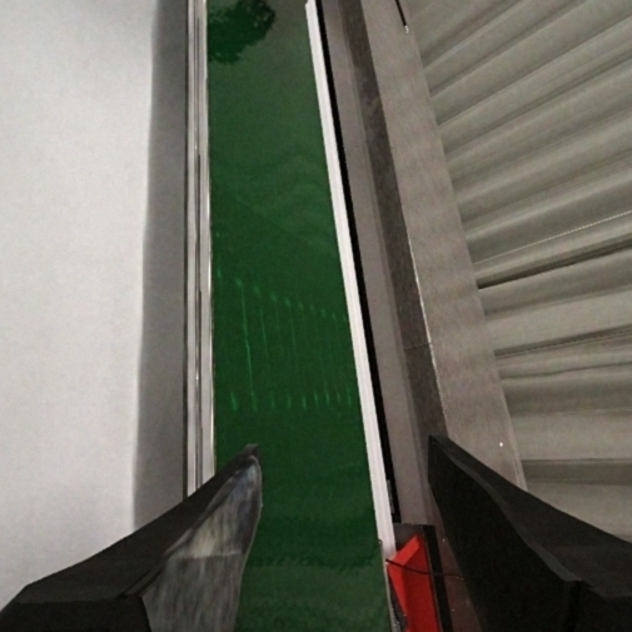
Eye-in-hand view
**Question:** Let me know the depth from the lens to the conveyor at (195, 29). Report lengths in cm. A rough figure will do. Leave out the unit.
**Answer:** 26

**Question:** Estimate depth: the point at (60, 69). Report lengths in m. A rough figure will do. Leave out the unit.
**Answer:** 0.23

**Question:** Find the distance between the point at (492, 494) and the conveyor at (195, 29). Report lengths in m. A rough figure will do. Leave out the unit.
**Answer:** 0.34

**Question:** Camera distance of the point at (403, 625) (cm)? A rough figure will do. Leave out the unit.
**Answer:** 23

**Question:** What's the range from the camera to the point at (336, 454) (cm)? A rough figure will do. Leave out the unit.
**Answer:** 23

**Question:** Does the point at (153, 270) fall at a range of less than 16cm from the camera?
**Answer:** no

